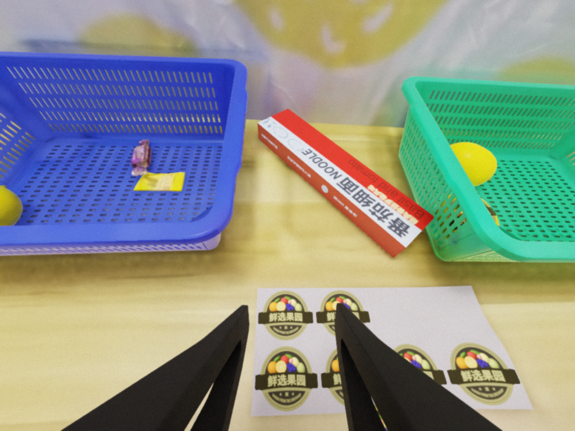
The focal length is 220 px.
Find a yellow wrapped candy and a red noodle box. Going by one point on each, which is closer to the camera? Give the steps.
Yellow wrapped candy: at (177, 179), depth ≈ 30.5 cm
Red noodle box: at (395, 229), depth ≈ 25.9 cm
Depths: 25.9 < 30.5
Closer: red noodle box
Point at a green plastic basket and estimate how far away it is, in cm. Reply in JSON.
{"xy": [528, 200], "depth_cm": 33.0}
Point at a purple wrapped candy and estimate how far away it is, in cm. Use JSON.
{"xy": [140, 159], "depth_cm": 30.6}
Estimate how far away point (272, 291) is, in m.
0.24
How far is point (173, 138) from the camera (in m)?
0.35
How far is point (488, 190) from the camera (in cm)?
33.6
